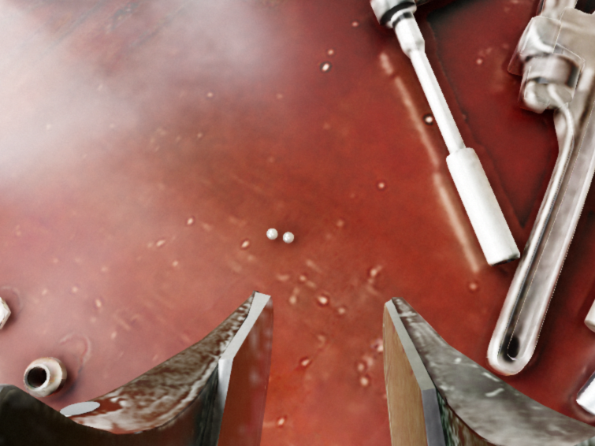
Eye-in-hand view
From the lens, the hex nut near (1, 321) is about 0.226 m away.
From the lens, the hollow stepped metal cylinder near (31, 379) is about 0.216 m away.
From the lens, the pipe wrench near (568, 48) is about 0.241 m away.
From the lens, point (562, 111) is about 0.237 m away.
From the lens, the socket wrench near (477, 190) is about 0.220 m away.
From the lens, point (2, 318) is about 0.226 m away.
